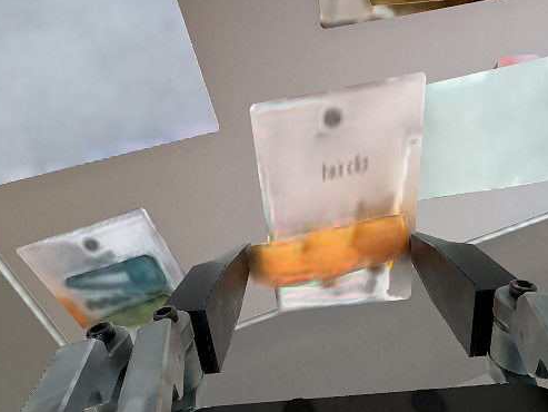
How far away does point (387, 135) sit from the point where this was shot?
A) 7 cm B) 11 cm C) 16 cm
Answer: B) 11 cm
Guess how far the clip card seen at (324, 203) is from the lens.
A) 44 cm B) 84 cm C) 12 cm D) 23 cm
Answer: C) 12 cm
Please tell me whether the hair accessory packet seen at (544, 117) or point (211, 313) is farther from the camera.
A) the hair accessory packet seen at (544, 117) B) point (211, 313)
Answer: A) the hair accessory packet seen at (544, 117)
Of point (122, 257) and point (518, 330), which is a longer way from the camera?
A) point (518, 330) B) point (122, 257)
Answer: B) point (122, 257)
